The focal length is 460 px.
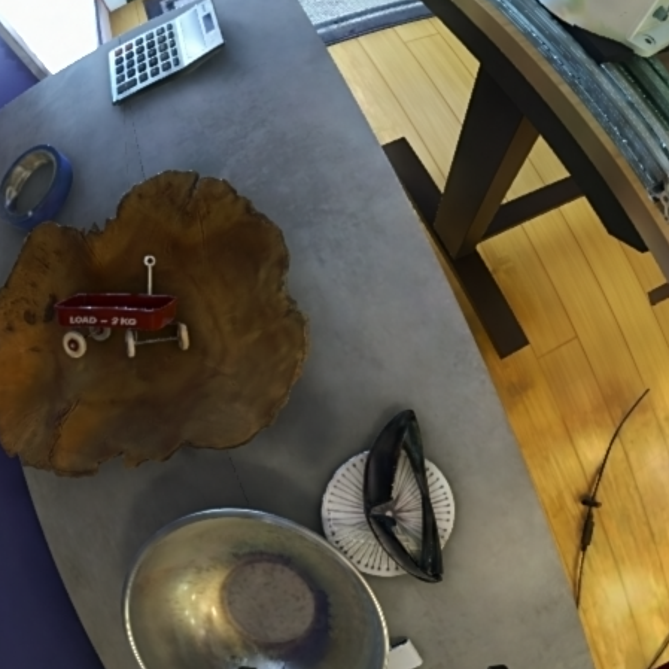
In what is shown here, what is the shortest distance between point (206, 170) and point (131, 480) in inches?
11.47

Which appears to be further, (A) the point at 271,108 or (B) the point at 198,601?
(A) the point at 271,108

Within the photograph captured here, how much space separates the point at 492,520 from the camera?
331mm

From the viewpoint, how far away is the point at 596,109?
0.351m

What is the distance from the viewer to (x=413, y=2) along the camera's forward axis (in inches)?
52.46

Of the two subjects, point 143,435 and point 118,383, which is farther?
point 118,383

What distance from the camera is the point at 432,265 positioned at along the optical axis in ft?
1.224

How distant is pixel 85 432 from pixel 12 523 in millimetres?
142

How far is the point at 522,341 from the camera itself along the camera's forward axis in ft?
3.180

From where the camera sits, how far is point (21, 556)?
325mm

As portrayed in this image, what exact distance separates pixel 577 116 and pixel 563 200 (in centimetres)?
74.7

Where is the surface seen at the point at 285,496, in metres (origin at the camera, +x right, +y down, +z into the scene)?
(-0.041, 0.129, 0.349)

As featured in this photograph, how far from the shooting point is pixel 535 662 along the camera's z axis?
0.302 metres

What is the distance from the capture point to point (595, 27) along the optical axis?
0.322m

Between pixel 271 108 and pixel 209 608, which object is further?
pixel 271 108

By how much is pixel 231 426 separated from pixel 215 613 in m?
0.172

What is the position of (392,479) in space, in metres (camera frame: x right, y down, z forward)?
(0.039, 0.098, 0.298)
